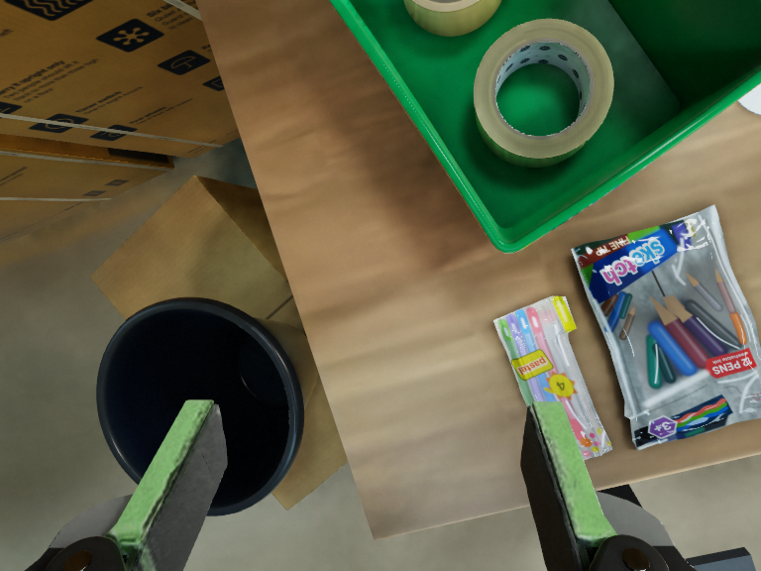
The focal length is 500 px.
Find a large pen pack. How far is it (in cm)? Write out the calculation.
Location: (692, 297)
Edges: (647, 229), (712, 431)
Size in the image = √((712 − 647)² + (431 − 229)²) = 212 px
Real size ≈ 19.0 cm
Distance = focal length × real size ÷ size in the image = 500 × 19.0 ÷ 212 = 44.8 cm
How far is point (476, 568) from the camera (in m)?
1.247
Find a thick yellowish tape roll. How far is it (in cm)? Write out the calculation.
Location: (496, 133)
Edges: (493, 43), (589, 139)
Size in the image = √((589 − 493)² + (139 − 43)²) = 136 px
Real size ≈ 11.3 cm
Distance = focal length × real size ÷ size in the image = 500 × 11.3 ÷ 136 = 41.5 cm
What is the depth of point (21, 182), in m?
0.918
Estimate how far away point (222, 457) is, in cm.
13.1
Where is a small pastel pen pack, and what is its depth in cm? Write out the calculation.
Location: (543, 329)
Edges: (528, 305), (585, 459)
Size in the image = √((585 − 528)² + (459 − 305)²) = 164 px
Real size ≈ 15.6 cm
Distance = focal length × real size ÷ size in the image = 500 × 15.6 ÷ 164 = 47.6 cm
